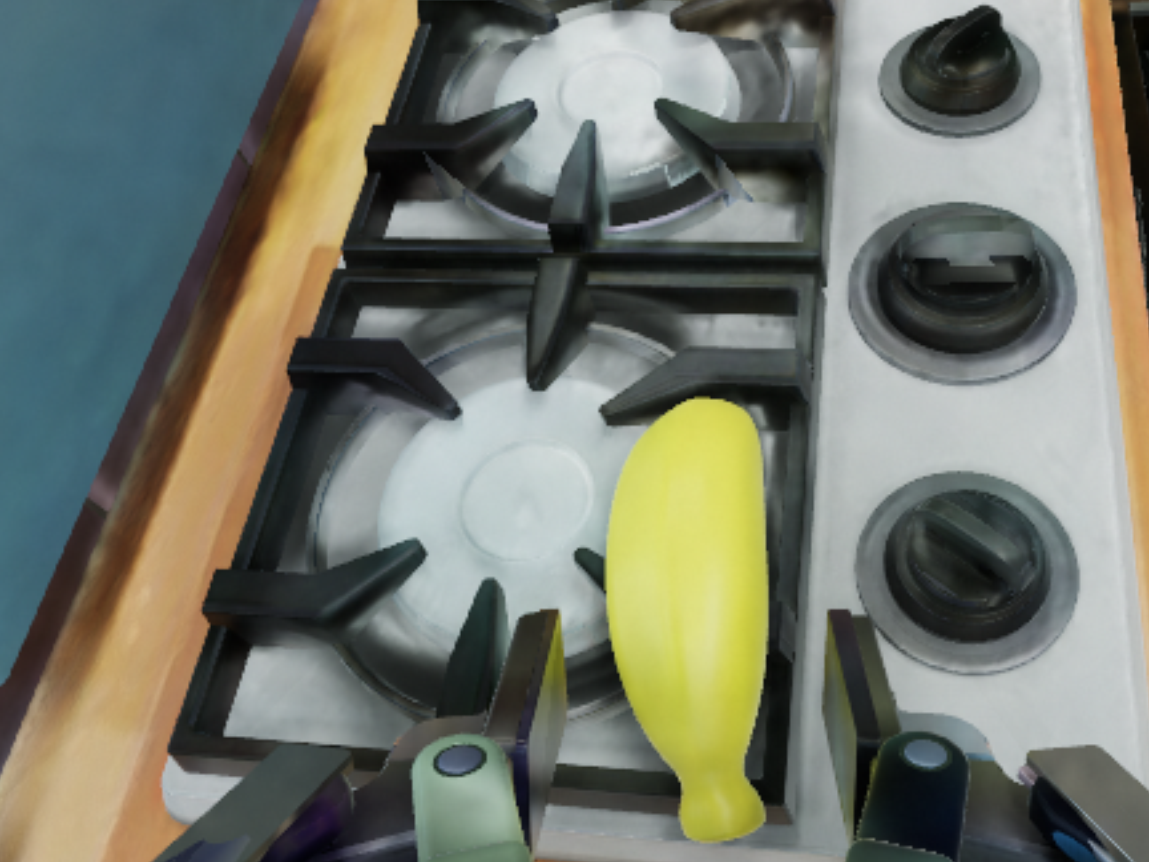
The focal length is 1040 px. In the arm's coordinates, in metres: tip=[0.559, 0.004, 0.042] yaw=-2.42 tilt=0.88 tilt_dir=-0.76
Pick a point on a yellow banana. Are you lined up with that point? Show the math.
Yellow banana: at (682, 653)
Going straight down, the gripper lands at: (698, 671)
Error right in the picture ≈ -0.004 m
Error up in the picture ≈ 0.003 m
Picture right, in the arm's axes = (cos(yaw), sin(yaw)) = (cos(-2.42), sin(-2.42)) = (-0.751, -0.661)
Picture up, in the arm's axes = (-sin(yaw), cos(yaw)) = (0.661, -0.751)
Move = error right × picture right + error up × picture up = -0.004 × (-0.751, -0.661) + 0.003 × (0.661, -0.751) = (0.005, 0.000) m
Goal = tip + move = (0.559, 0.004) + (0.005, 0.000) = (0.564, 0.004) m
Length of the move = √(0.005² + 0.000²) = 0.005 m
Lined up (within 0.02 m)? 0.005 < 0.02, so yes
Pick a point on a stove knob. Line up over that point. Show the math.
Stove knob: at (966, 557)
Going straight down, the gripper lands at: (698, 671)
Error right in the picture ≈ 0.054 m
Error up in the picture ≈ 0.032 m
Picture right, in the arm's axes = (cos(yaw), sin(yaw)) = (cos(-2.42), sin(-2.42)) = (-0.751, -0.661)
Picture up, in the arm's axes = (-sin(yaw), cos(yaw)) = (0.661, -0.751)
Move = error right × picture right + error up × picture up = 0.054 × (-0.751, -0.661) + 0.032 × (0.661, -0.751) = (-0.019, -0.060) m
Goal = tip + move = (0.559, 0.004) + (-0.019, -0.060) = (0.540, -0.056) m
Length of the move = √((-0.019)² + (-0.060)²) = 0.063 m
Lined up before the move (within 0.02 m)? 0.063 ≥ 0.02, so no
